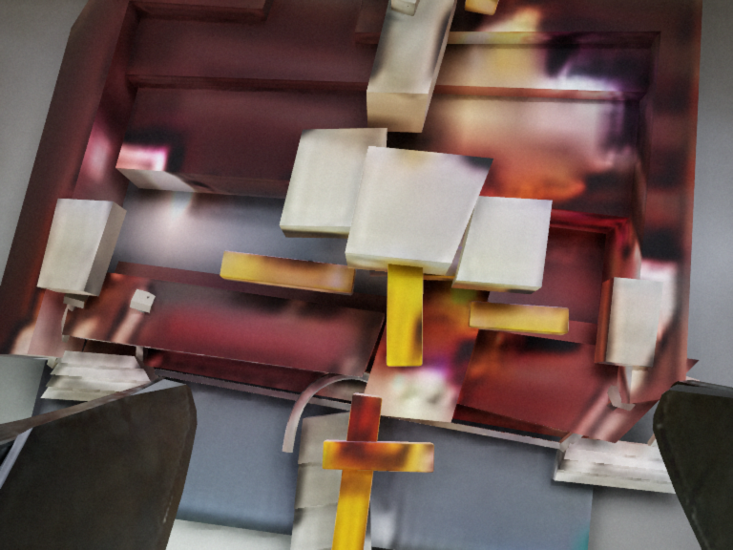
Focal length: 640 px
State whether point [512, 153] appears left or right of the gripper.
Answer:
right
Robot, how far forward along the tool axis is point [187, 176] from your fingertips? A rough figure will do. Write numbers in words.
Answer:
eleven centimetres
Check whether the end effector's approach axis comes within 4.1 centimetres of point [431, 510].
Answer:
no
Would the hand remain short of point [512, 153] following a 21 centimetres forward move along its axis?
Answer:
no
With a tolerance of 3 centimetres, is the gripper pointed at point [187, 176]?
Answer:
no
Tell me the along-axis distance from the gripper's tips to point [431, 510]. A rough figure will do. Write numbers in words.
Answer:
three centimetres
